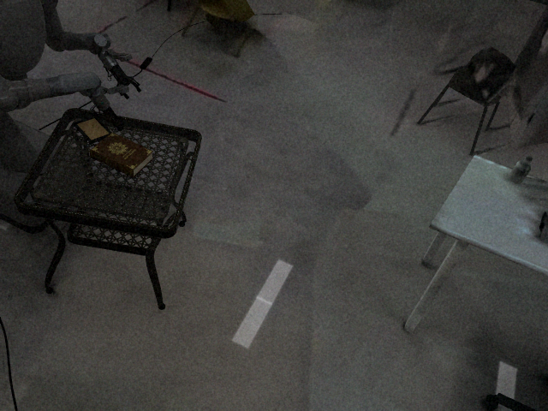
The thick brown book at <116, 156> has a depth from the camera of 7.4 feet.
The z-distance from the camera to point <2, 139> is 8.4 feet.
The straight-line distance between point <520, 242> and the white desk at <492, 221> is 0.5 feet.
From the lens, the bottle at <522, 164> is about 7.9 feet away.
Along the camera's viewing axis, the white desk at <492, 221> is 7.4 feet out.
